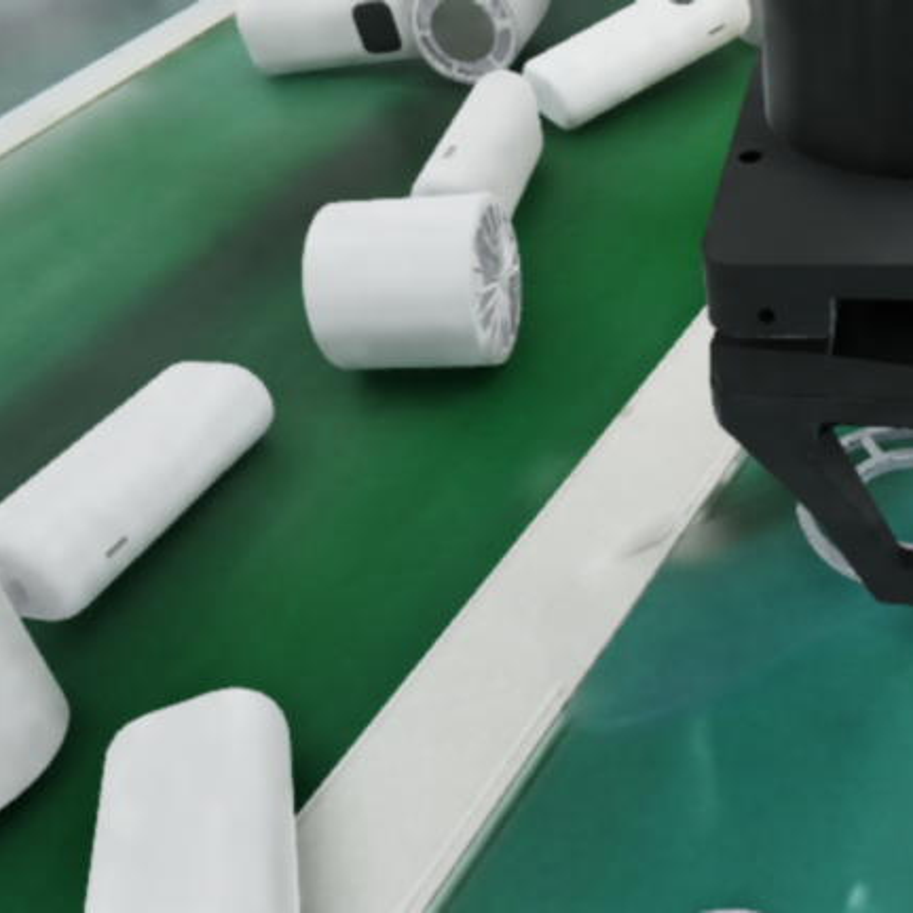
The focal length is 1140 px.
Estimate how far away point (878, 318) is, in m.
0.185
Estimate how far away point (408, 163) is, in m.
0.494
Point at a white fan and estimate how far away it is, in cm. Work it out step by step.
Pixel: (446, 252)
Edge pixels: (325, 206), (513, 231)
Size in the image = sqrt((513 - 325)^2 + (231 - 206)^2) = 190 px
Real size: about 6.0 cm
Distance from the camera = focal length * real size / size in the image = 1140 * 6.0 / 190 = 36.0 cm
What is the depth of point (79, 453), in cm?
31.9
